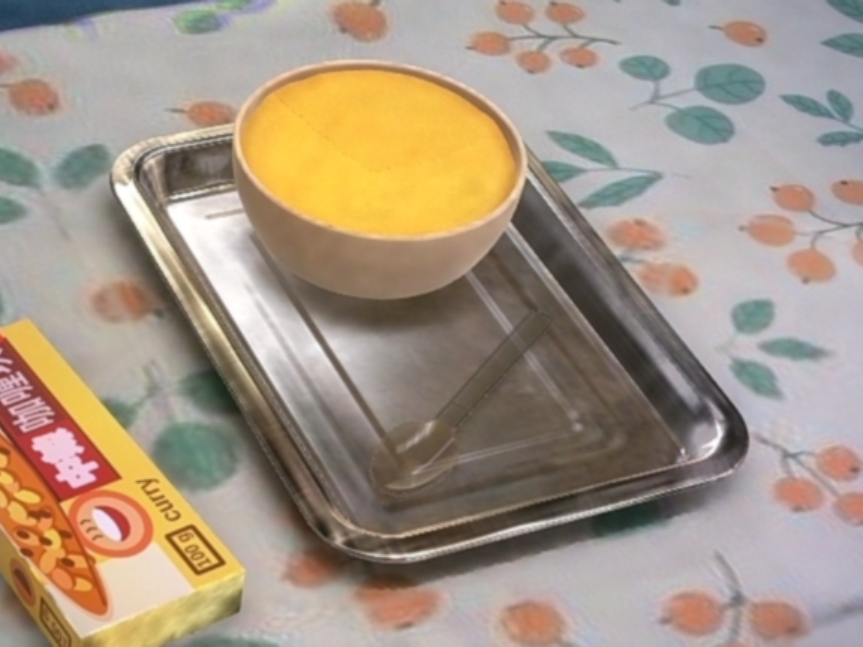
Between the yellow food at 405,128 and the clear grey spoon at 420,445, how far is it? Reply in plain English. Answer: Best guess: 0.146 m.
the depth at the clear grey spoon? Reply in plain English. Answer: Maybe 0.916 m.
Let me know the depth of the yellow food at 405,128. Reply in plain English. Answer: 0.991 m, roughly.
